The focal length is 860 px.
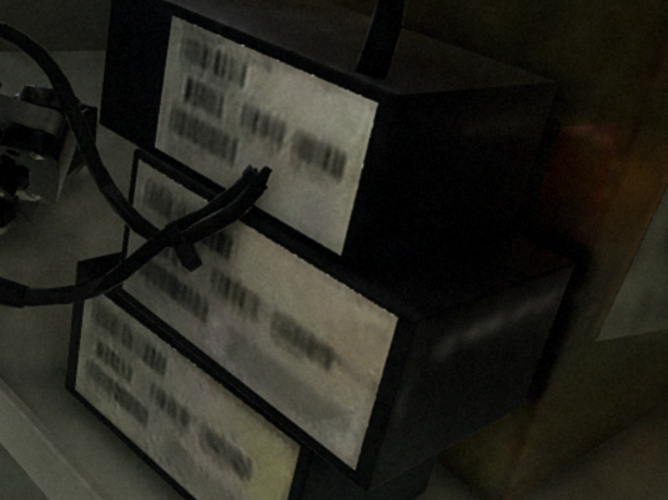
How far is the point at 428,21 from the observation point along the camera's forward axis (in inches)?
11.49

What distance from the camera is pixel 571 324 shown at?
0.911ft

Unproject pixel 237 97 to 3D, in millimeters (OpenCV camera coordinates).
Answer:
(-25, -40, 224)

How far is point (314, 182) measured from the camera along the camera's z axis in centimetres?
21.2

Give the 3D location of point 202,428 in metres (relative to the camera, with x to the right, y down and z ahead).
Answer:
(-0.040, 0.054, 0.259)

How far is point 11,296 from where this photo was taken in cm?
22.3

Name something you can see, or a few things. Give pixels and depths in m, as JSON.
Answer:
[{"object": "black box", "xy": [247, 50], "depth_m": 0.219}]

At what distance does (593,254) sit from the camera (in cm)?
26.7

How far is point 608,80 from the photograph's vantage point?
252 mm

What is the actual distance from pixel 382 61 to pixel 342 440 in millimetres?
93

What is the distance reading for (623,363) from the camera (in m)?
0.329

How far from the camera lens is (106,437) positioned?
293 millimetres
